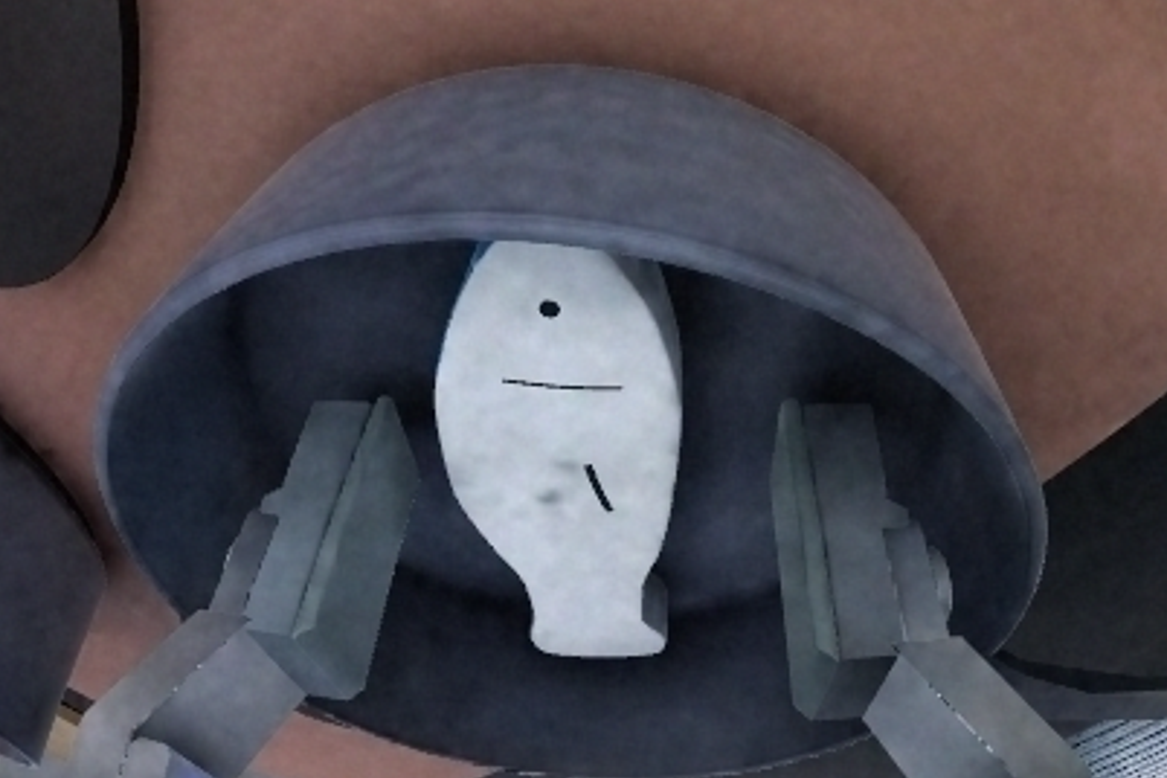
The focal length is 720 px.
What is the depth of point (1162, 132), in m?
0.081
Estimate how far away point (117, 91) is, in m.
0.071
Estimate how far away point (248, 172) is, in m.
0.085
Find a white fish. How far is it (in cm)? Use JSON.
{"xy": [518, 407], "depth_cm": 8.6}
